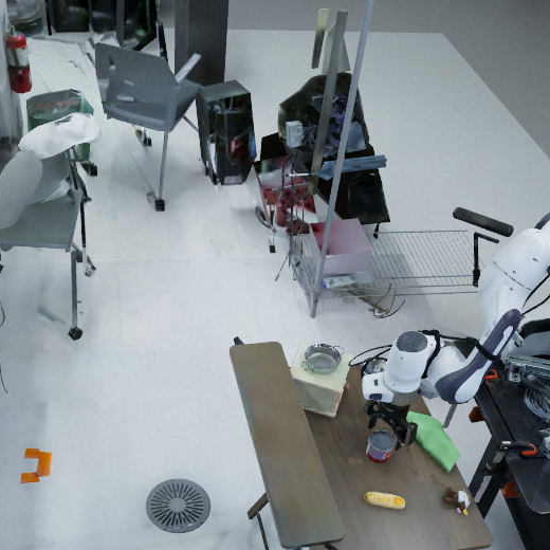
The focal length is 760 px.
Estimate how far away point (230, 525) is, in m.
2.628
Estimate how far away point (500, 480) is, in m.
2.199
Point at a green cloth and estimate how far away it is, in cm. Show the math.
Position in the image: (435, 444)
Opposite edges: (414, 412), (453, 464)
Apparent span = sqrt((453 - 414)^2 + (464 - 412)^2) = 65 px
Physical span: about 17.4 cm
Depth = focal length * physical span / apparent span = 760 * 17.4 / 65 = 203.4 cm
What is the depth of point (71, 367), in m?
3.126
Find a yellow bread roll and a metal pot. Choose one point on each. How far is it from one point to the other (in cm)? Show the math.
Yellow bread roll: pixel (369, 497), depth: about 187.0 cm
Metal pot: pixel (323, 368), depth: about 205.6 cm
Difference in the image plane: about 32.5 cm
Depth difference = 205.6 - 187.0 = 18.6 cm
Straight-line distance = sqrt(difference in the image plane^2 + depth difference^2) = sqrt(32.5^2 + 18.6^2) = 37.4 cm
